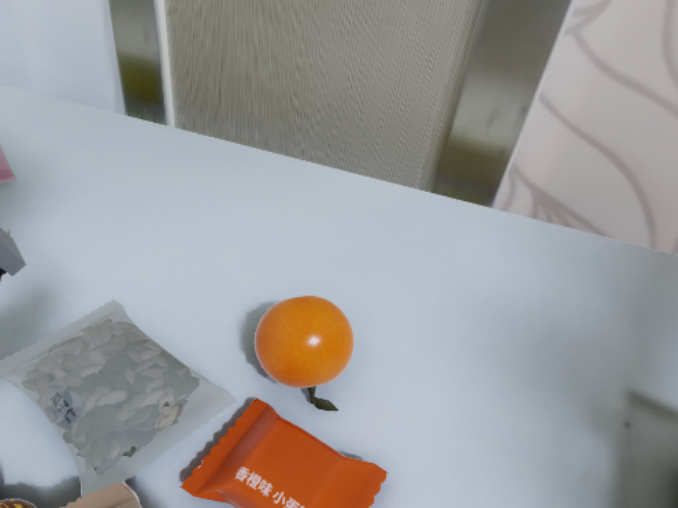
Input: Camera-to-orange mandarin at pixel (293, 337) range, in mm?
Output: Around 222 millimeters.
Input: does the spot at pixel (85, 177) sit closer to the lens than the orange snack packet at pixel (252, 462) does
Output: No.
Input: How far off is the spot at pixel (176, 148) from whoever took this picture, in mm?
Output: Around 415 millimeters.
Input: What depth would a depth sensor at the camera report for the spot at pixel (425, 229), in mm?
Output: Around 370 millimeters.
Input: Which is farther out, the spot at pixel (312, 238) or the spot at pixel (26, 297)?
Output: The spot at pixel (312, 238).
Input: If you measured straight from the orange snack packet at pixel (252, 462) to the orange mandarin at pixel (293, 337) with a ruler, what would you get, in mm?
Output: Around 54 millimeters.
